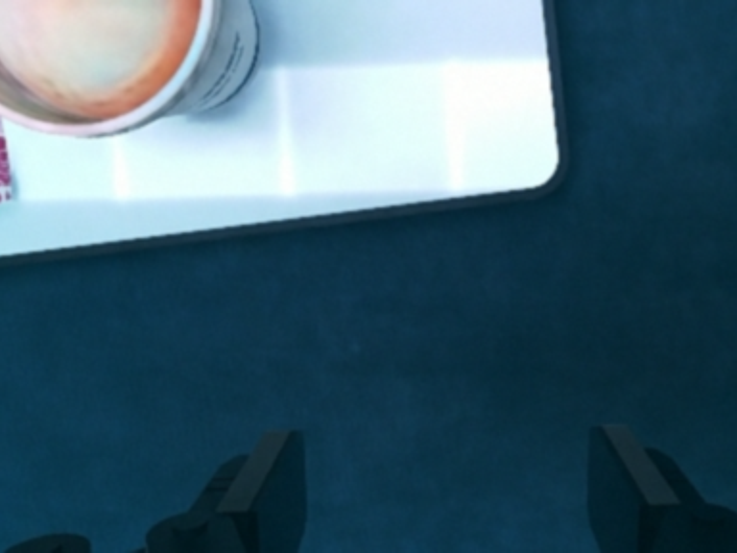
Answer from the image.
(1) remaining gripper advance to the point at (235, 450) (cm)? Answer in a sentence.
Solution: Along the gripper's pointing direction, the point at (235, 450) lies ahead of the fingertips by 14.6 cm.
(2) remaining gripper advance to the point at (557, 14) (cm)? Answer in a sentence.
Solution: Along the gripper's pointing direction, the point at (557, 14) lies ahead of the fingertips by 14.6 cm.
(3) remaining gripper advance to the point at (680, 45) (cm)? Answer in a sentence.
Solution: Along the gripper's pointing direction, the point at (680, 45) lies ahead of the fingertips by 14.4 cm.
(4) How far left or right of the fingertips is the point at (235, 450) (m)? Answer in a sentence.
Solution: The lateral move that lines the hand up with the point at (235, 450) is 0.084 m left.
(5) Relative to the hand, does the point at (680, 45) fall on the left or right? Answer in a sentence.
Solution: To grasp the point at (680, 45), the jaws have to slide right.
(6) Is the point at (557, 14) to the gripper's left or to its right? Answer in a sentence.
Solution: Relative to the gripper, the point at (557, 14) is on the right.
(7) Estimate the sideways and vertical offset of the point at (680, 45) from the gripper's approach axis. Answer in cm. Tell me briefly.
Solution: Go 8.7 cm right and 10.2 cm up.
